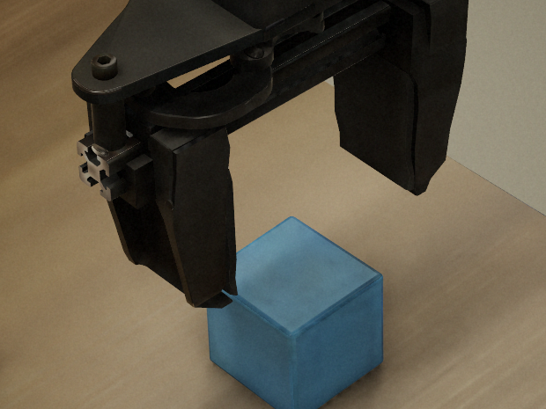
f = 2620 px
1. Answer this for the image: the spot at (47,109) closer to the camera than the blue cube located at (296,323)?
No.
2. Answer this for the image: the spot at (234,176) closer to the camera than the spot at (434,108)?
No.
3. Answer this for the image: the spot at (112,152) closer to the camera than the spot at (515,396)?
Yes.
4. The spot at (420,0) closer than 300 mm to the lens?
No.
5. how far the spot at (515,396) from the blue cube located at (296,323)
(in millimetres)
~58 mm.
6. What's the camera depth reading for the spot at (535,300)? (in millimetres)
~637 mm.
